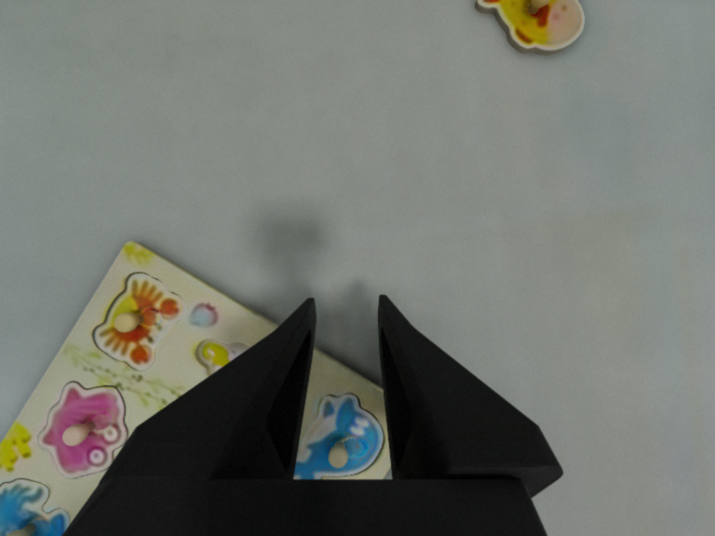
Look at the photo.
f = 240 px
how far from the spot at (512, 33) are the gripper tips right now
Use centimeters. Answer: 20.3 cm
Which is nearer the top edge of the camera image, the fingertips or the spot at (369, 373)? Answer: the fingertips
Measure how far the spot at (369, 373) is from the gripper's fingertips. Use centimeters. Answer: 7.0 cm
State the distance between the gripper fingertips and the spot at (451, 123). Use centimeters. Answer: 13.9 cm
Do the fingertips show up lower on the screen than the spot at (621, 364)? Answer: no
